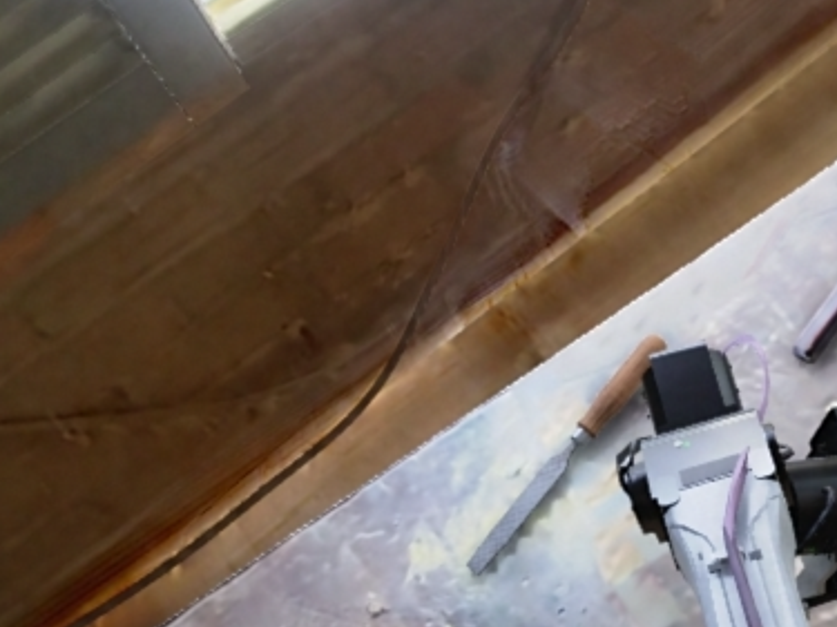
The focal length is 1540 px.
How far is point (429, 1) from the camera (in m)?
1.685
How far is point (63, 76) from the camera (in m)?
1.388
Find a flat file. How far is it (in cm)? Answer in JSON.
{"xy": [559, 462], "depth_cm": 115.2}
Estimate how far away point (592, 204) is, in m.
2.092
